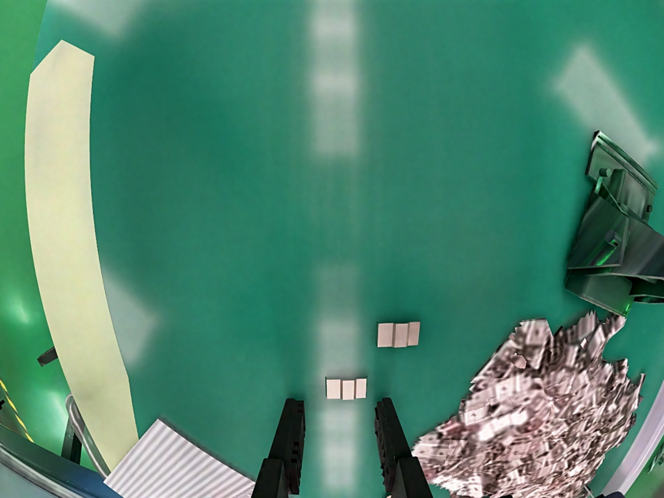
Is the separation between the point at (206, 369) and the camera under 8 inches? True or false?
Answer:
True
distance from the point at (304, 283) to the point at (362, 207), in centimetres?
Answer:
Around 3.5 centimetres, point to point.
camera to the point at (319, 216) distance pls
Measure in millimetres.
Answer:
About 113 millimetres from the camera.
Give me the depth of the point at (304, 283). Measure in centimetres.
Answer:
About 11.8 centimetres from the camera.
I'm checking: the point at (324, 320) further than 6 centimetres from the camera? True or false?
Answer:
True
